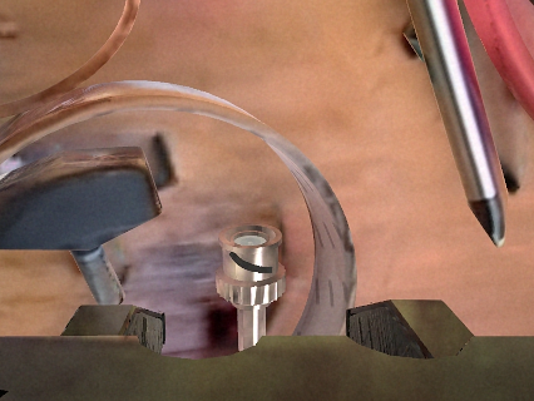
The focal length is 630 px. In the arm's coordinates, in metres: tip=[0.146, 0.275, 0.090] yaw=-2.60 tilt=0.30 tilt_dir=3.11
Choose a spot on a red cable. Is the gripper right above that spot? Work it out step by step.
Red cable: pixel (529, 89)
Where the gripper would land: (221, 292)
Offset right in the picture: about 0.068 m
Offset up in the picture: about 0.038 m
Picture right, in the arm's axes = (cos(yaw), sin(yaw)) = (cos(-2.60), sin(-2.60)) = (-0.857, -0.516)
Picture up, in the arm's axes = (-sin(yaw), cos(yaw)) = (0.516, -0.857)
Move = offset right * picture right + offset up * picture up = 0.068 * (-0.857, -0.516) + 0.038 * (0.516, -0.857) = (-0.039, -0.068) m
Goal = tip + move = (0.146, 0.275) + (-0.039, -0.068) = (0.107, 0.207) m
Distance to move = sqrt((-0.039)^2 + (-0.068)^2) = 0.078 m
Lined up (within 0.02 m)? 0.078 >= 0.02, so no
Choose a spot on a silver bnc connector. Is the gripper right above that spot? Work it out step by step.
Silver bnc connector: pixel (251, 255)
Where the gripper would land: (221, 292)
Offset right in the picture: about 0.006 m
Offset up in the picture: about 0.009 m
Picture right, in the arm's axes = (cos(yaw), sin(yaw)) = (cos(-2.60), sin(-2.60)) = (-0.857, -0.516)
Picture up, in the arm's axes = (-sin(yaw), cos(yaw)) = (0.516, -0.857)
Move = offset right * picture right + offset up * picture up = 0.006 * (-0.857, -0.516) + 0.009 * (0.516, -0.857) = (0.000, -0.011) m
Goal = tip + move = (0.146, 0.275) + (0.000, -0.011) = (0.146, 0.264) m
Distance to move = sqrt(0.000^2 + (-0.011)^2) = 0.011 m
Lined up (within 0.02 m)? 0.011 < 0.02, so yes
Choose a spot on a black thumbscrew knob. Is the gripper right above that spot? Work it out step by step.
Black thumbscrew knob: pixel (77, 206)
Where the gripper would land: (221, 292)
Offset right in the picture: about -0.027 m
Offset up in the picture: about 0.022 m
Picture right, in the arm's axes = (cos(yaw), sin(yaw)) = (cos(-2.60), sin(-2.60)) = (-0.857, -0.516)
Picture up, in the arm's axes = (-sin(yaw), cos(yaw)) = (0.516, -0.857)
Move = offset right * picture right + offset up * picture up = -0.027 * (-0.857, -0.516) + 0.022 * (0.516, -0.857) = (0.034, -0.005) m
Goal = tip + move = (0.146, 0.275) + (0.034, -0.005) = (0.180, 0.270) m
Distance to move = sqrt(0.034^2 + (-0.005)^2) = 0.034 m
Lined up (within 0.02 m)? 0.034 >= 0.02, so no
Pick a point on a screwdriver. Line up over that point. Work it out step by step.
Screwdriver: pixel (439, 29)
Where the gripper would land: (221, 292)
Offset right in the picture: about 0.042 m
Offset up in the picture: about 0.052 m
Picture right, in the arm's axes = (cos(yaw), sin(yaw)) = (cos(-2.60), sin(-2.60)) = (-0.857, -0.516)
Picture up, in the arm's axes = (-sin(yaw), cos(yaw)) = (0.516, -0.857)
Move = offset right * picture right + offset up * picture up = 0.042 * (-0.857, -0.516) + 0.052 * (0.516, -0.857) = (-0.009, -0.066) m
Goal = tip + move = (0.146, 0.275) + (-0.009, -0.066) = (0.137, 0.209) m
Distance to move = sqrt((-0.009)^2 + (-0.066)^2) = 0.067 m
Lined up before the move (within 0.02 m)? 0.067 >= 0.02, so no
